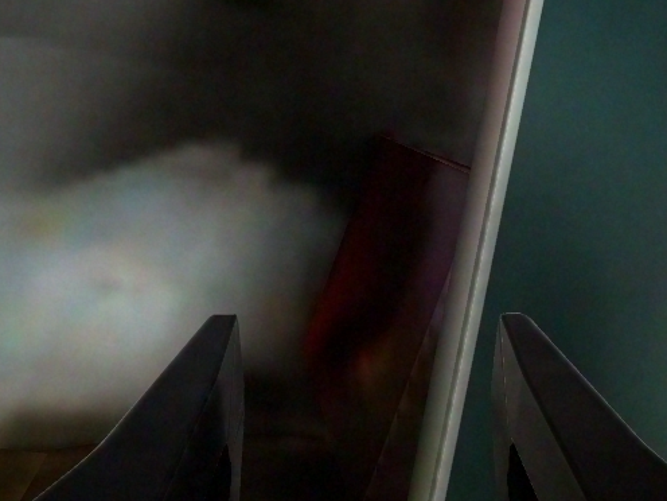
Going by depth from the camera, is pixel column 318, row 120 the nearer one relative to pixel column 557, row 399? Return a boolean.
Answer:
False
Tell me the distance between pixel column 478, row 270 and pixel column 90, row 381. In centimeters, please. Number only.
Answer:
76.4
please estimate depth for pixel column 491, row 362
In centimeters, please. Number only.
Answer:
19.0
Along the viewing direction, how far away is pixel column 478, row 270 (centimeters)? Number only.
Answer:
18.7
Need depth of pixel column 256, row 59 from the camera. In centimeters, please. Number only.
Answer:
87.4
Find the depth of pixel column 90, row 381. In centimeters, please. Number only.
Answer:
90.6
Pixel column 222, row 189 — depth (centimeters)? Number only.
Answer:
88.9
